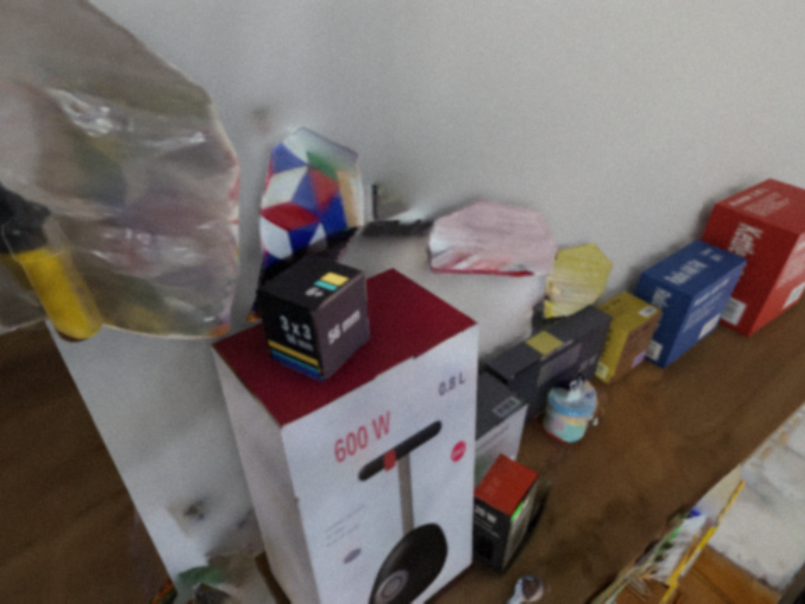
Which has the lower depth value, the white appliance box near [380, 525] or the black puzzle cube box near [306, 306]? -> the black puzzle cube box
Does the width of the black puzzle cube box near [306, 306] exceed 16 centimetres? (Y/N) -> N
